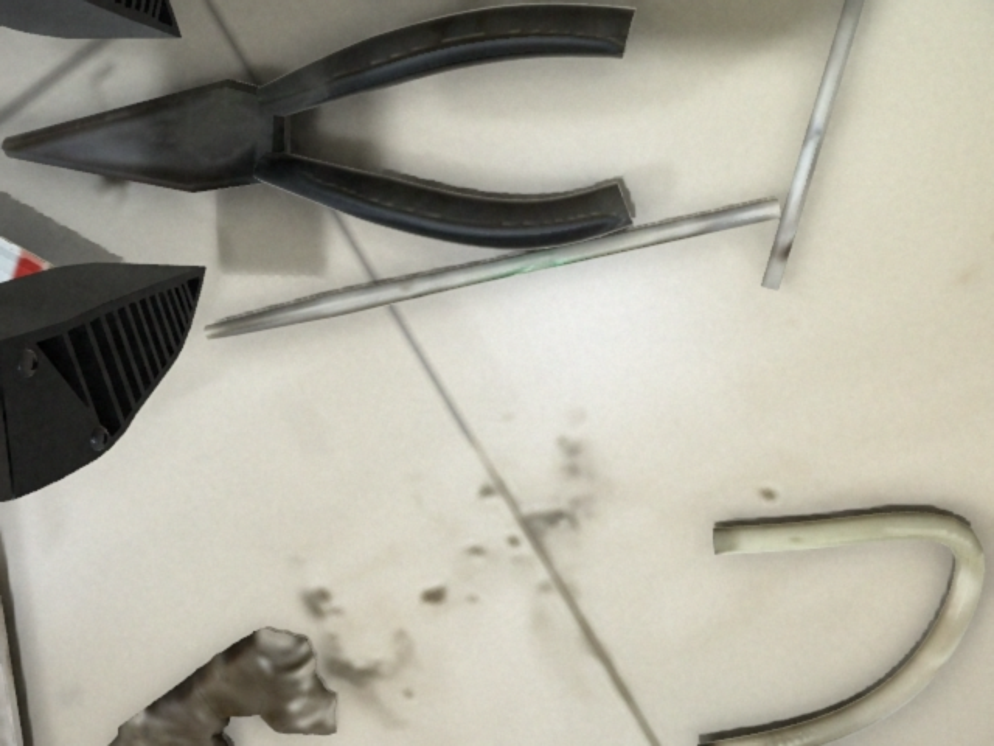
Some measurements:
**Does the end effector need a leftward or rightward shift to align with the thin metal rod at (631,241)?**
right

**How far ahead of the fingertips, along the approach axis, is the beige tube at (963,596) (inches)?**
2.0in

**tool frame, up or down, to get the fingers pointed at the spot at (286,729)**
down

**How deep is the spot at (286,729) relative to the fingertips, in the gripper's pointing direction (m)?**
0.056m

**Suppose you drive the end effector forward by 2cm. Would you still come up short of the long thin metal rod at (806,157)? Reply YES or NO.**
YES

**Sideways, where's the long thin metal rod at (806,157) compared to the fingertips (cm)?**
13.6cm to the right

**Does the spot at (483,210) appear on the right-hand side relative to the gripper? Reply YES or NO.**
YES

